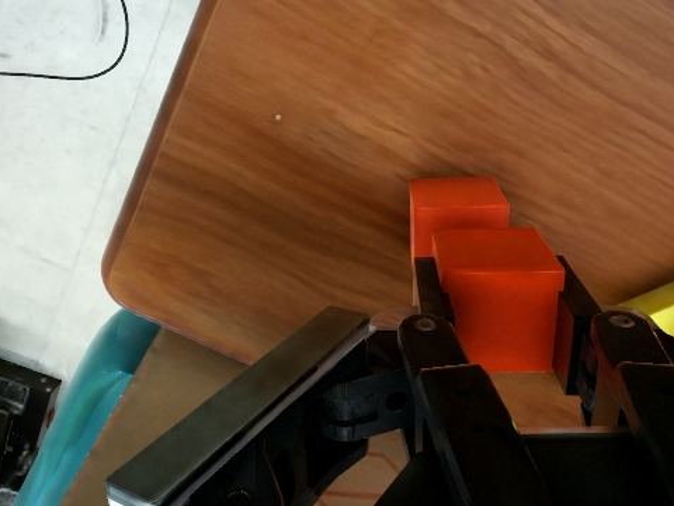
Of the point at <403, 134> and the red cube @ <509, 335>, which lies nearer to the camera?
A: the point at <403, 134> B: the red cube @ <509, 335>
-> B: the red cube @ <509, 335>
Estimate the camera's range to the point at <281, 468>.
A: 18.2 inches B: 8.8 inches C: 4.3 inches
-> C: 4.3 inches
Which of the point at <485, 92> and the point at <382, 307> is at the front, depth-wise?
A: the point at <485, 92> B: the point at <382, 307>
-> A: the point at <485, 92>
